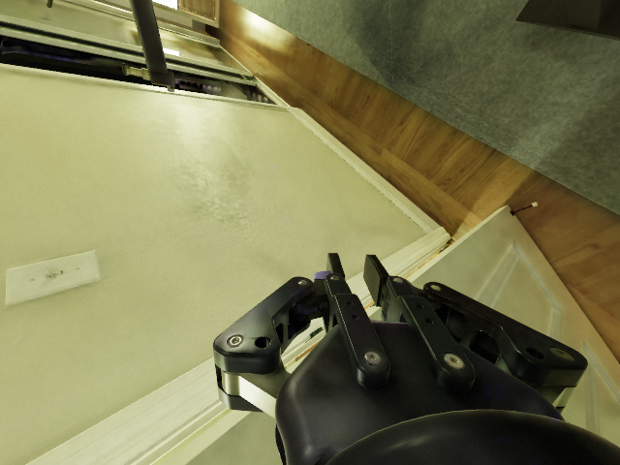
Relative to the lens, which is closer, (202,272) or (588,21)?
(202,272)

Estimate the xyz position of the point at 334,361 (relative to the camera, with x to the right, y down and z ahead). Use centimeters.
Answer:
(0.8, 4.4, 7.4)

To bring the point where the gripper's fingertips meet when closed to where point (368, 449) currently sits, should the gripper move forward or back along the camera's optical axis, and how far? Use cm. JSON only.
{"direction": "back", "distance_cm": 13.3}

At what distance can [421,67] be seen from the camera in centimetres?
100.4

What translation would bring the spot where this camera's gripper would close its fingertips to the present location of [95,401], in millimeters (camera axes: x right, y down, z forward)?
(-365, 236, 167)

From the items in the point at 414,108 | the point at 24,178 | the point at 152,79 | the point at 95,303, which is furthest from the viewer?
the point at 414,108

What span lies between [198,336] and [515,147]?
1.220 metres

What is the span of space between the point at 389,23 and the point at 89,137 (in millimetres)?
1373

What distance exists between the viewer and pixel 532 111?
2.566 feet

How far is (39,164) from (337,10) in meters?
1.560

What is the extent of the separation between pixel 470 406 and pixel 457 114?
1.208m

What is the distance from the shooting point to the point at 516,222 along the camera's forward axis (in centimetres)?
84.8

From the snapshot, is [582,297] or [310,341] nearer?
[310,341]

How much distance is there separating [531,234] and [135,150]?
152.7 cm

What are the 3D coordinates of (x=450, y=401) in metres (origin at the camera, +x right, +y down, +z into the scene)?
(0.041, 0.049, 0.063)

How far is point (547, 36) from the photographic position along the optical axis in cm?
71.7

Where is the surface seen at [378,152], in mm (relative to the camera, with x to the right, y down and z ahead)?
(402, -470, 1274)

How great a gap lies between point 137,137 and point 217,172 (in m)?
0.323

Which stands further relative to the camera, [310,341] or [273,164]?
[273,164]

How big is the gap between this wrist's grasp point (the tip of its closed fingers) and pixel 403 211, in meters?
1.034

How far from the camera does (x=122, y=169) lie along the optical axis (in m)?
0.679

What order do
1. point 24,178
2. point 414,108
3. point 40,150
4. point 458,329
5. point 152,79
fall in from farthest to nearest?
point 414,108
point 40,150
point 24,178
point 152,79
point 458,329

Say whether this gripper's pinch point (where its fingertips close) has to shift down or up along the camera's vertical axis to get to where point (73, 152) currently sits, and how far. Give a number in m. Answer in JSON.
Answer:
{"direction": "up", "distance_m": 0.269}

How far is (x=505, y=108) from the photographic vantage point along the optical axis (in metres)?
0.831

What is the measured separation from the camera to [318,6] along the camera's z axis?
1.337m

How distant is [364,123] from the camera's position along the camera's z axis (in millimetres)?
1295

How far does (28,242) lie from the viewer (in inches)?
17.90
